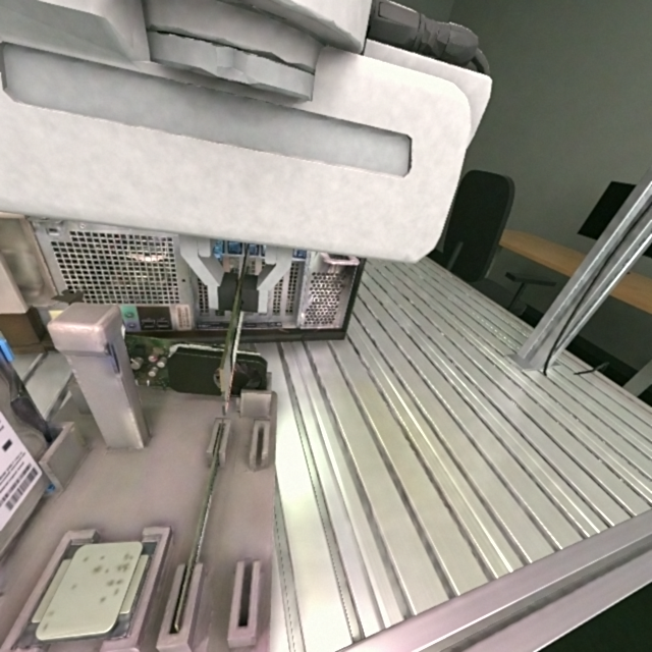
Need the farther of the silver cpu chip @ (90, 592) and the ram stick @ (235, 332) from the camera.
the silver cpu chip
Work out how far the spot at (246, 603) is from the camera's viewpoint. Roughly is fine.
0.19 meters
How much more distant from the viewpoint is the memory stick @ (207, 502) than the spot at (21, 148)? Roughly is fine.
0.12 meters
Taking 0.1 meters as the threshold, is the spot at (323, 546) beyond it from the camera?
yes
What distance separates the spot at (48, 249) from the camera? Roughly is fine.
0.29 meters
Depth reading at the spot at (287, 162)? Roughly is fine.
0.11 meters
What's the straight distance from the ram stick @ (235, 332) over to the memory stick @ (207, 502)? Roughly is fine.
0.16 meters
